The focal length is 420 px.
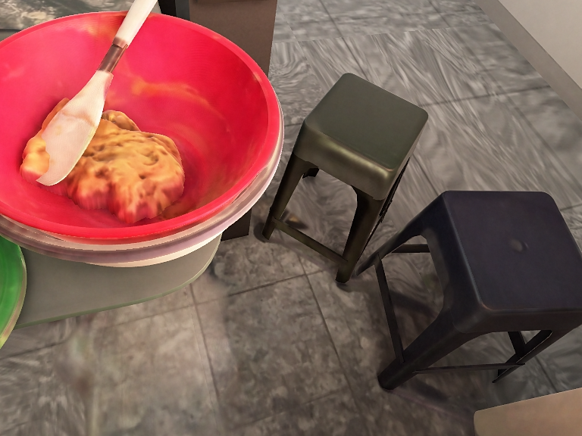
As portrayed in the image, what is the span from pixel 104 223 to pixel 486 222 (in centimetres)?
75.1

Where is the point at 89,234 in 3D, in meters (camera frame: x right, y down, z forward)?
(-0.132, 0.011, 0.277)

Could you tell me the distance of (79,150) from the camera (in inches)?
14.59

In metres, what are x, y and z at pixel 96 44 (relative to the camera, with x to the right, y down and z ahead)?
(-0.190, -0.170, 0.413)

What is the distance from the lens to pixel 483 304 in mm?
770

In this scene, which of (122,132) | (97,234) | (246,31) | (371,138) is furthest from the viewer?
(371,138)

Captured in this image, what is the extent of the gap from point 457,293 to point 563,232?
10.90 inches

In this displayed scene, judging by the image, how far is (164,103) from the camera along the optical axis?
45.6cm

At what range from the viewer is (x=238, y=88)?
417mm

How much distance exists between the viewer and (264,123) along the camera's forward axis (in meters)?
0.38

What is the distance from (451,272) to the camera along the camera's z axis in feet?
2.80

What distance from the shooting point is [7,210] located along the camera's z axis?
10.90 inches

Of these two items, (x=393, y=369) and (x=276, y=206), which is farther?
(x=276, y=206)

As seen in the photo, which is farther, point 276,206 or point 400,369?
point 276,206

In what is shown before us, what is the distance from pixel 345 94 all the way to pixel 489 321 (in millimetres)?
583

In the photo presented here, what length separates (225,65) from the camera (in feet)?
1.37

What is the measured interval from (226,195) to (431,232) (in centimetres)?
70.7

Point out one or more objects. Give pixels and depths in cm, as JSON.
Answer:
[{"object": "lumpy dough", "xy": [150, 166], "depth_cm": 38.7}, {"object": "green stool", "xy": [391, 128], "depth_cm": 96.5}, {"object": "dark stool", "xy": [498, 252], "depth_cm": 83.5}, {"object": "white spatula", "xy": [69, 138], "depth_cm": 37.3}]
